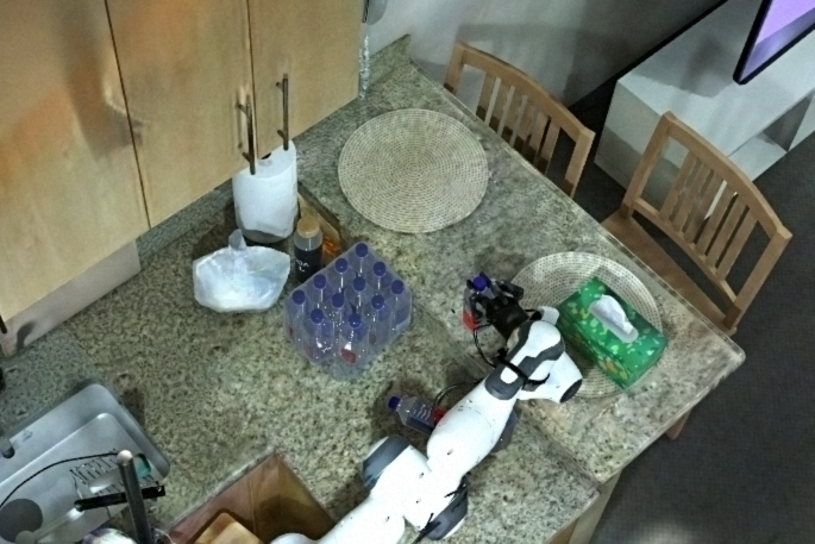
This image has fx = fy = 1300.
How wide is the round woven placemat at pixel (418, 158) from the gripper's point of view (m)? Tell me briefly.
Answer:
Approximately 0.38 meters.
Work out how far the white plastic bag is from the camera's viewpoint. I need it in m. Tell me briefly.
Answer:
Approximately 3.11 meters.
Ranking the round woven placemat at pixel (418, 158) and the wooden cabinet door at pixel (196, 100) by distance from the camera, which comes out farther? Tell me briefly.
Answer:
The round woven placemat is deeper.
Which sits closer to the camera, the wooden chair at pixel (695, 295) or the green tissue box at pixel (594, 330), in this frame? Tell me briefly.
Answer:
Should be the green tissue box.
